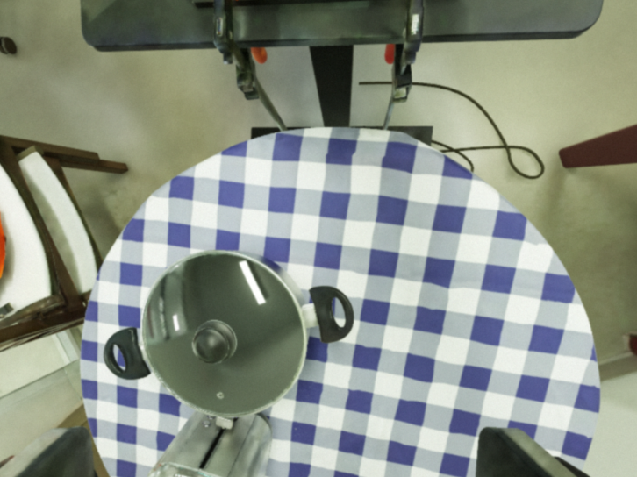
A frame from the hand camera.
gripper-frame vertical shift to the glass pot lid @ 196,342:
Down 93 mm.
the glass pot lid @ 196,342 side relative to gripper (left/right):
Left.
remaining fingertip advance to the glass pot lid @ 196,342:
334 mm.
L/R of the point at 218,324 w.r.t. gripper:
Left.
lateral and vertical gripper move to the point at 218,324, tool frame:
Left 96 mm / down 75 mm.
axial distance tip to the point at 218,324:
352 mm.
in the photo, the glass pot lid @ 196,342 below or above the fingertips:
Above.
